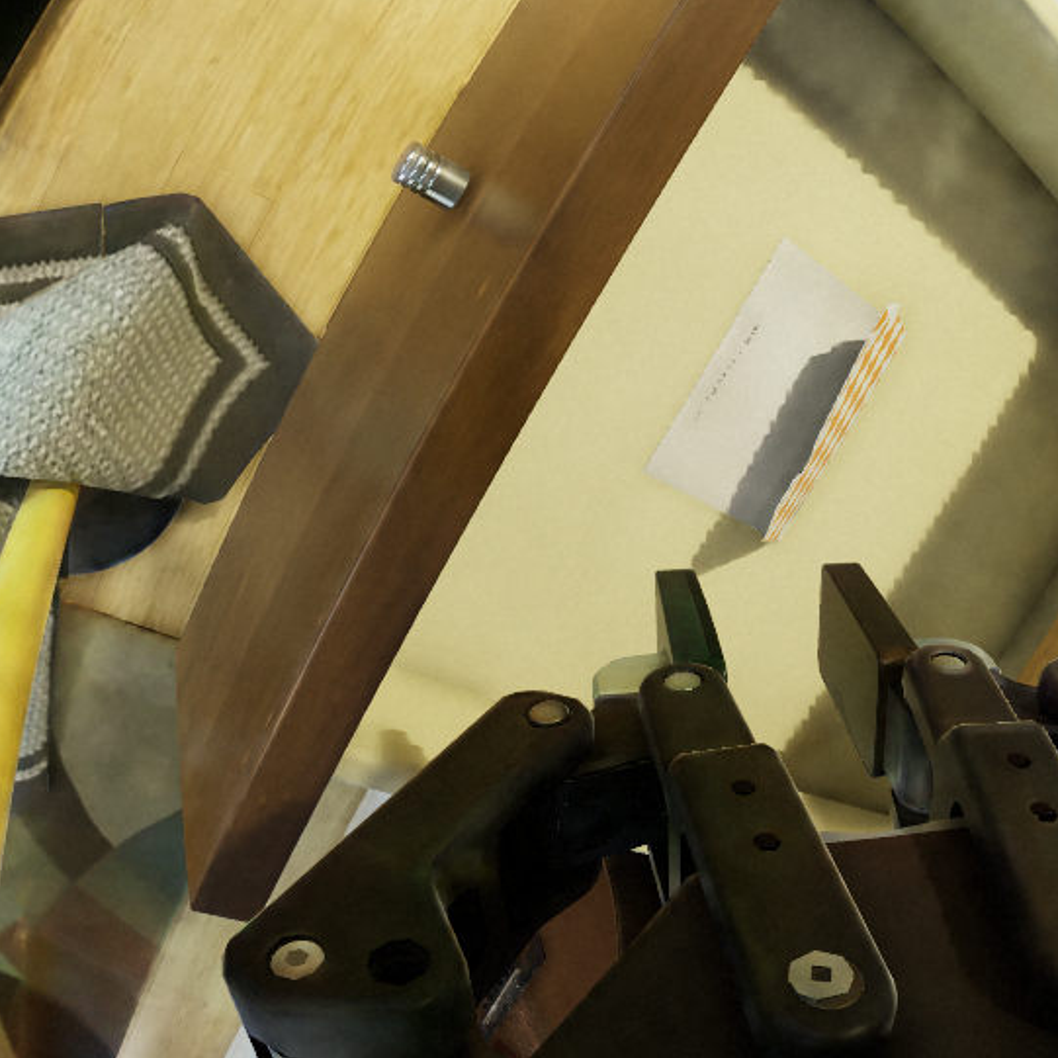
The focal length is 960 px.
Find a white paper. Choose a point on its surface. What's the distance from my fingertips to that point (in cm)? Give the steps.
Where the fingertips would meet: at (760, 622), depth ≈ 17.1 cm
White paper: at (794, 399), depth ≈ 33.5 cm
Ahead = object depth − fingertip depth = 33.5 − 17.1 = 16.4 cm
Right of the fingertips ≈ 4.2 cm
Down from the fingertips ≈ -7.1 cm
Straight-line distance = √(ahead² + right² + down²) = √(16.4² + 4.2² + (-7.1)²) = 18.4 cm
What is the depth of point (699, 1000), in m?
0.078
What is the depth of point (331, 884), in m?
0.090
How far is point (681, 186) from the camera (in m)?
0.284
